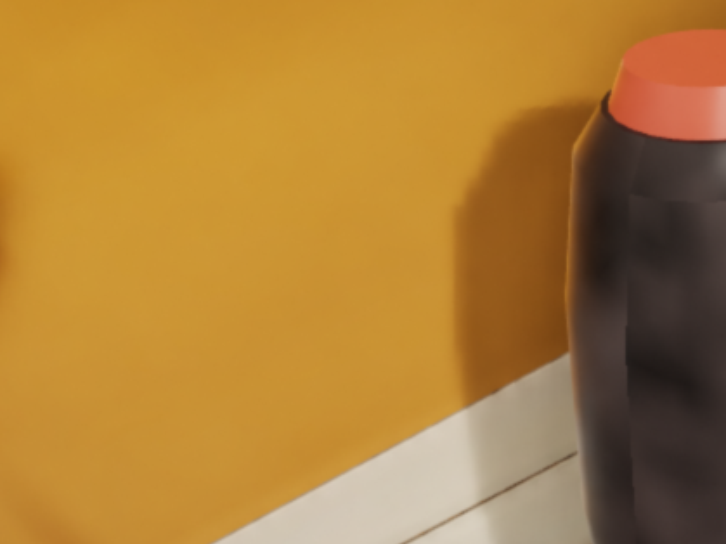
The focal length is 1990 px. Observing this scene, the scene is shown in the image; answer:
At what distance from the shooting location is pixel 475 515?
23.0 cm

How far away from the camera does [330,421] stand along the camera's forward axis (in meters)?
0.229

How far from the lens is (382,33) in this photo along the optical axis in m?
0.213

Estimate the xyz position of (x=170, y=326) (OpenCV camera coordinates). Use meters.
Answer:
(-0.021, 0.006, 0.226)

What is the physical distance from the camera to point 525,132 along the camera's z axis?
215 mm

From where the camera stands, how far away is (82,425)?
0.758ft

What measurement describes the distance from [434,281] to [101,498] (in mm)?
47

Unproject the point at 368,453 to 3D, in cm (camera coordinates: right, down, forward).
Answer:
(0.1, 2.1, 23.0)

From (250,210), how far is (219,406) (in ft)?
0.078

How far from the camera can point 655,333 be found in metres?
0.161

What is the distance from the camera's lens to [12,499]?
235 millimetres

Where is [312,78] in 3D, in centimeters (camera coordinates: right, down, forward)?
(-0.5, -2.1, 21.5)

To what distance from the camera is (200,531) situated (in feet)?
0.769

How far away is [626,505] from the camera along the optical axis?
0.560 ft
